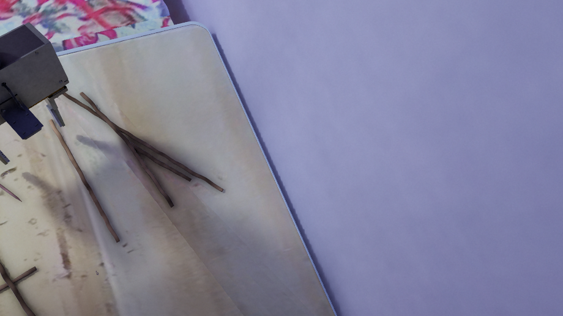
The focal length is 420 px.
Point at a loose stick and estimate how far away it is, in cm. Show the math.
Pixel: (117, 239)
Opposite edges: (50, 119), (118, 241)
Apparent size = √((118 - 50)² + (241 - 119)²) = 140 px
Real size ≈ 21.1 cm
Depth = focal length × real size / apparent size = 420 × 21.1 / 140 = 63.3 cm
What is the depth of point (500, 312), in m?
0.33
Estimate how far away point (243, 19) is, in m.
0.63
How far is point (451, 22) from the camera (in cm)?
29.3
